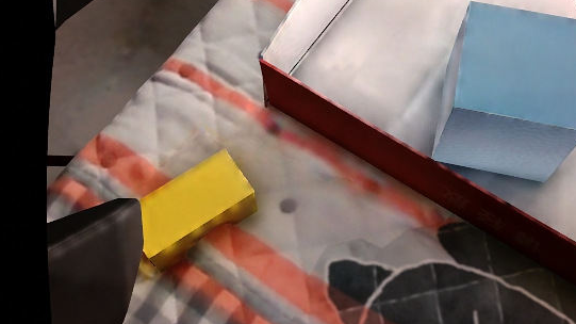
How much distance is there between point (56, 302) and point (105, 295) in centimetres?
1.6

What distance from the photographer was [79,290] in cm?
9.2

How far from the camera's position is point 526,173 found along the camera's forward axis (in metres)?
0.33

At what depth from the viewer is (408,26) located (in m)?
0.38

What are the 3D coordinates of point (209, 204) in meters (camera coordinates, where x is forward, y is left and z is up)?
(0.310, 0.038, -0.020)

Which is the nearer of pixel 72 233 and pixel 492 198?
pixel 72 233

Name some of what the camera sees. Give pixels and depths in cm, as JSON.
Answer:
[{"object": "yellow block", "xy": [173, 223], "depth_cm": 30.7}, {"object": "blue cube", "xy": [512, 94], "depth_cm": 29.0}]

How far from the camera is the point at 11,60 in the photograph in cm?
1.7

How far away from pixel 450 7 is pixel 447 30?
0.65 inches

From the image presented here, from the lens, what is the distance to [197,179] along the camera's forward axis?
316mm

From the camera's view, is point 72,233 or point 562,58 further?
point 562,58

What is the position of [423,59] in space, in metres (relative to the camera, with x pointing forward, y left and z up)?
(0.367, -0.078, 0.059)

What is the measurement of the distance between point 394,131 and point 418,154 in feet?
0.16

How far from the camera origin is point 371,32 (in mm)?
376

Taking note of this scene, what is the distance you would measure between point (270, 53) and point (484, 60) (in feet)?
0.35

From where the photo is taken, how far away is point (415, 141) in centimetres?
34.6

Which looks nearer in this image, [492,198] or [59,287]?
[59,287]

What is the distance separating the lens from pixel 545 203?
12.97 inches
